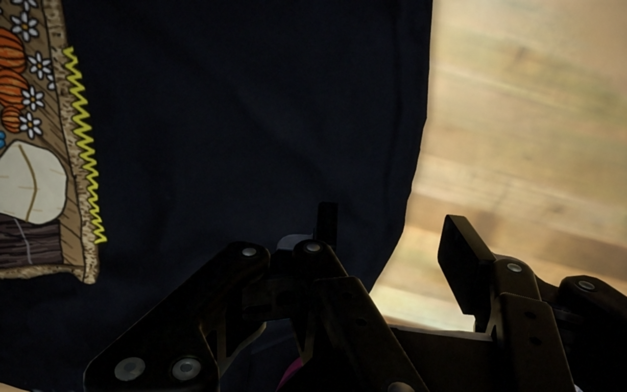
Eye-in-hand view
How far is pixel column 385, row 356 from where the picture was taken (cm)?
Approx. 7.7 cm

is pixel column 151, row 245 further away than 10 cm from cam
Yes

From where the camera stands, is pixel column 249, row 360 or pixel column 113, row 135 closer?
Pixel column 113, row 135

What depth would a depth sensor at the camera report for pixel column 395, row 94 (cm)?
Approx. 25.1 cm

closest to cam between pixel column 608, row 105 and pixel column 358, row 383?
Pixel column 358, row 383

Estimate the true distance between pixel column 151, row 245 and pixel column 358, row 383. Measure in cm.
Approx. 25.6 cm

